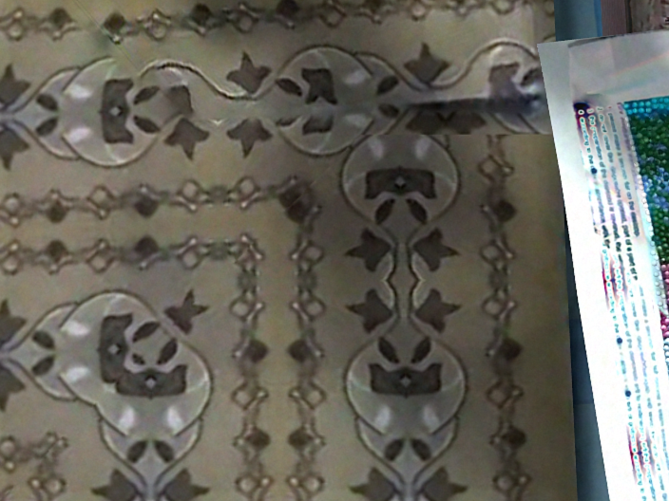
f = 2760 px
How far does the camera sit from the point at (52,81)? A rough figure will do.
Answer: Close to 5 feet.
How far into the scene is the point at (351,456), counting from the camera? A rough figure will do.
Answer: Looks like 5 feet.
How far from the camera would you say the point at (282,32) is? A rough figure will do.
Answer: It's 5 feet away.
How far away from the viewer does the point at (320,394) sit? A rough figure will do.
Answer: Approximately 5 feet.
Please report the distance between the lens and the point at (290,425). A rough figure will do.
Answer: 5 feet.
